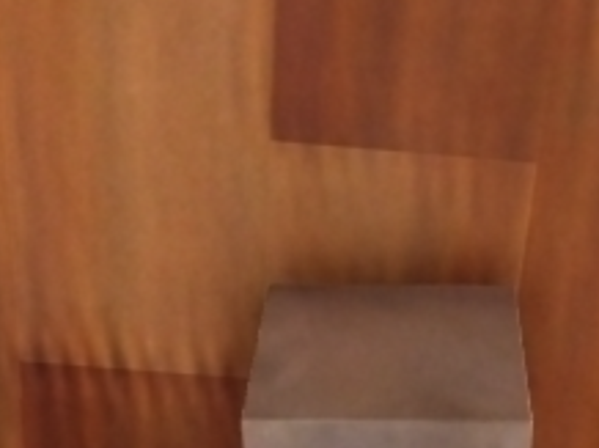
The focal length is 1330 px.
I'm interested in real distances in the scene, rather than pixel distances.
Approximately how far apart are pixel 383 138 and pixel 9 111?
0.042 meters

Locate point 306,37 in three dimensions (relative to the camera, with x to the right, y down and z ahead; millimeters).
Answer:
(1, -20, 146)

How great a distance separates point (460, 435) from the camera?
0.131 m

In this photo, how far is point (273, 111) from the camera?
150 millimetres

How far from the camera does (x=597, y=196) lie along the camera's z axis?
0.151 m

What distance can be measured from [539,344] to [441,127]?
0.101 ft

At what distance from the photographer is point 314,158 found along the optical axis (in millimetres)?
152

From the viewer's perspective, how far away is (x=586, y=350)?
0.526 feet

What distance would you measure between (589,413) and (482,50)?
0.162 feet

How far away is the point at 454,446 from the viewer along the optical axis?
0.132 metres

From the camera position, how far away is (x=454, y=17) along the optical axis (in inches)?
5.67

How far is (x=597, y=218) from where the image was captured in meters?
0.153

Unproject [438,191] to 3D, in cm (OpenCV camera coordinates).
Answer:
(1.6, -0.4, 15.3)

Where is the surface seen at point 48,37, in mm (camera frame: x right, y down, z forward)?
(-27, -20, 149)

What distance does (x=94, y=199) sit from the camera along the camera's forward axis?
15.7cm

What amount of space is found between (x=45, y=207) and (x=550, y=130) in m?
0.059
